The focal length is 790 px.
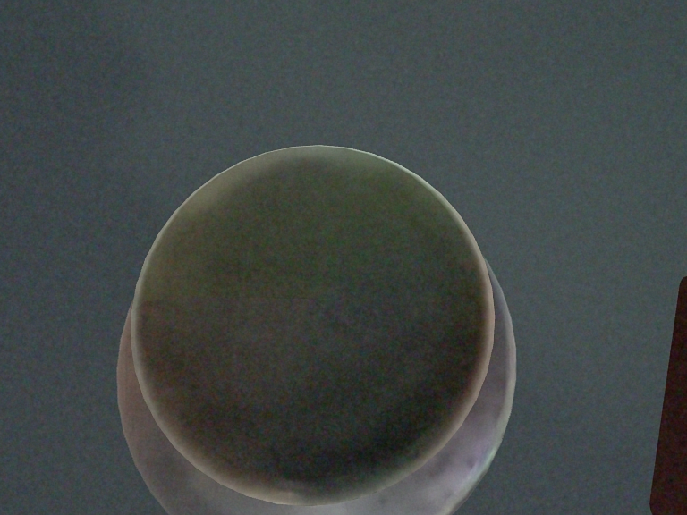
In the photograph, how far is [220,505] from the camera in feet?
0.356

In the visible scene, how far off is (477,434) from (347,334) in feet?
0.154

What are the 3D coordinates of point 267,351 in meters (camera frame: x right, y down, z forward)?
(-0.007, 0.009, 0.072)

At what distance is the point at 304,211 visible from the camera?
0.248 ft

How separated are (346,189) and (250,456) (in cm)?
2.7

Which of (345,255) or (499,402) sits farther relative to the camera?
(499,402)

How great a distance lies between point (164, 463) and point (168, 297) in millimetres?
44

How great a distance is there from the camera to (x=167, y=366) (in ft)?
0.240

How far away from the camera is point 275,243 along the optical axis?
2.94 inches

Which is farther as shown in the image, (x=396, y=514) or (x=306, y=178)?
(x=396, y=514)

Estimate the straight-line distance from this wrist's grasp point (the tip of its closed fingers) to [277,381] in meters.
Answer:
0.003

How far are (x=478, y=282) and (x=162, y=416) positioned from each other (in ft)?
0.110

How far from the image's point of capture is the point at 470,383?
7.7 cm

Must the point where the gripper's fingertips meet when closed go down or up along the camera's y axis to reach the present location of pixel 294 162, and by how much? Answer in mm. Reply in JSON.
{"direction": "up", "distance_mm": 22}

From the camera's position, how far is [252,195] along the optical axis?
0.077 metres

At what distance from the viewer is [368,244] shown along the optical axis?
0.246ft

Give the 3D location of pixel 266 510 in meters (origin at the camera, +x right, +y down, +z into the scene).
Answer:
(-0.011, 0.035, 0.108)

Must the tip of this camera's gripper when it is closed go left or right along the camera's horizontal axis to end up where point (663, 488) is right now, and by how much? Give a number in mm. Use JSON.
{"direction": "right", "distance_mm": 32}

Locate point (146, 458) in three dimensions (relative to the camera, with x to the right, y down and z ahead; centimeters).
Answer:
(-2.8, 2.8, 11.1)

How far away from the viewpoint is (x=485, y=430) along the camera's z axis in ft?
0.367

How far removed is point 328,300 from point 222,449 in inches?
0.66

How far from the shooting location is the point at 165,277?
2.96 inches

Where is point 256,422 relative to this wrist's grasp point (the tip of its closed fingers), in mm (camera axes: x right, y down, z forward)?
(-4, 3, 1)

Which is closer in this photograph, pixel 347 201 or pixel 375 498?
pixel 347 201
